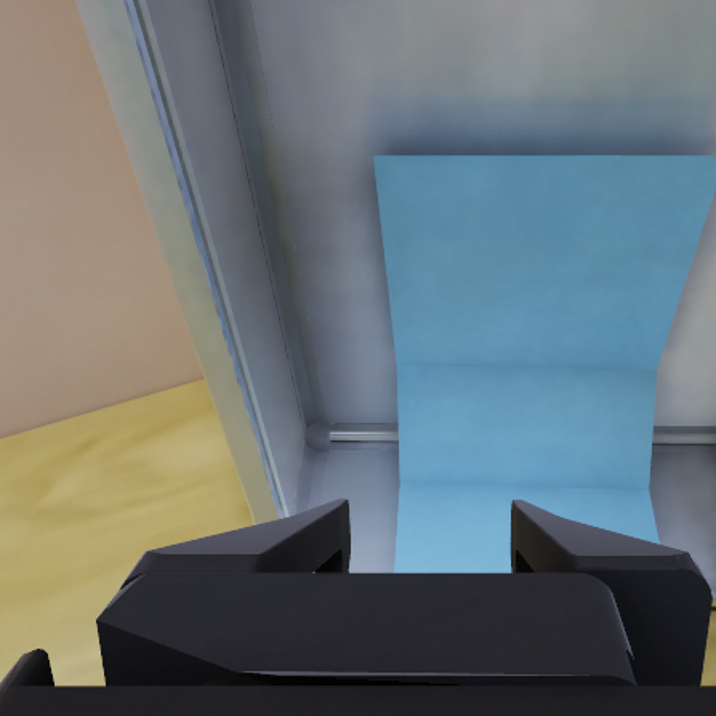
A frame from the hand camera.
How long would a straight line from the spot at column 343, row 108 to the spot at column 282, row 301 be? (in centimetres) 8.0cm
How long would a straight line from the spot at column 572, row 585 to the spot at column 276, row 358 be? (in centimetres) 20.0cm
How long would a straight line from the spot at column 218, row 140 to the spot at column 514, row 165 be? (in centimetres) 8.5cm
